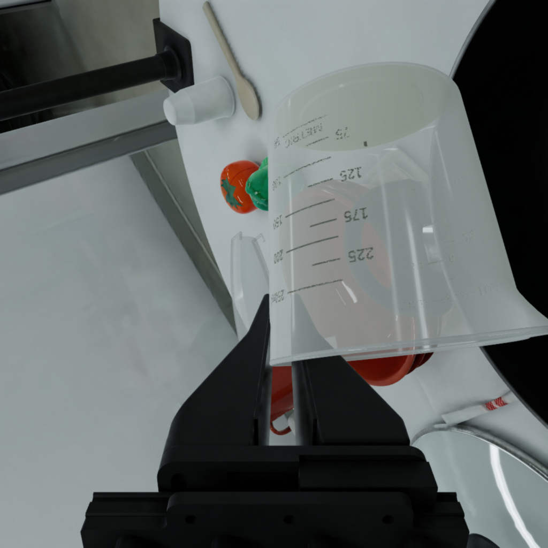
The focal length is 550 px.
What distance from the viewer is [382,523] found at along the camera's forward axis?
111mm

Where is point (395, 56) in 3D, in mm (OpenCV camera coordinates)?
(87, -155, 391)

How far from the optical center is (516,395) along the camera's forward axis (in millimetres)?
275

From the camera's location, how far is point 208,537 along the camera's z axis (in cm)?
11.3

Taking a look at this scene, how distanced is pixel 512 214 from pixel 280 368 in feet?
1.474

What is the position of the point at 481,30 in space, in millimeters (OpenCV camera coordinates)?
(83, -97, 218)

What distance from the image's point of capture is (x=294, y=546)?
0.114 meters

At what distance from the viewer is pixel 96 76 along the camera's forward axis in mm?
613

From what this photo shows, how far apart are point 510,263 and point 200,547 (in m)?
0.247

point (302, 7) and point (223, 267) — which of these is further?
point (223, 267)

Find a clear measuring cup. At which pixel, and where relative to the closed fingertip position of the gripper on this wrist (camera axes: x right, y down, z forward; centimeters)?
(385, 230), offset (2.7, -2.4, -5.1)

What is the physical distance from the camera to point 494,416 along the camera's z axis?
0.456m

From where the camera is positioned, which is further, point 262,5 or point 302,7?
point 262,5

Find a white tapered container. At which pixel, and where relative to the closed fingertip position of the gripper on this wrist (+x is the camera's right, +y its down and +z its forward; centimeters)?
(204,102), offset (-7.6, -19.4, 37.9)

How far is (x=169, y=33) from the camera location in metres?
0.648

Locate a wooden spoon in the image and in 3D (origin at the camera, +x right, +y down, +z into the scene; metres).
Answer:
(244, 92), at (-0.031, -0.189, 0.569)

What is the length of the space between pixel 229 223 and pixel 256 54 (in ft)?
0.836

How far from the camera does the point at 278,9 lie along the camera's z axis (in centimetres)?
47.6

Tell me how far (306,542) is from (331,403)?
0.114ft

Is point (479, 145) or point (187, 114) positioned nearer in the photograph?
point (479, 145)
